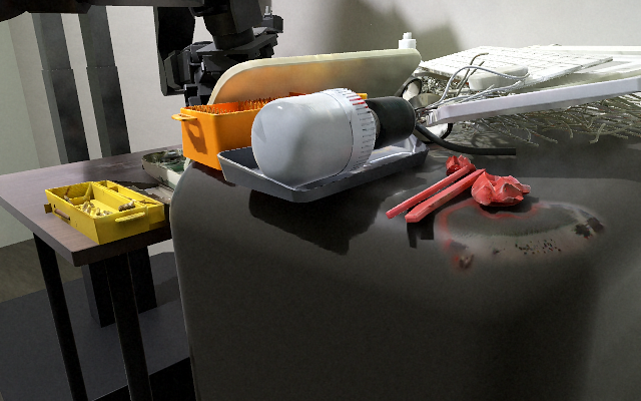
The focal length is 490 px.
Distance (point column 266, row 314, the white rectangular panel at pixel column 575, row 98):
26.1 centimeters
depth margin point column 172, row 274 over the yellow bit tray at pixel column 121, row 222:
102.7 centimeters
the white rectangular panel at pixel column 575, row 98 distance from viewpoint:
31.5 centimeters
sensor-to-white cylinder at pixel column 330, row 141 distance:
30.6 centimeters
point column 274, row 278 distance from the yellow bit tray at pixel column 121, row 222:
19.0 centimeters
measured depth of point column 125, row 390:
100.3 centimeters
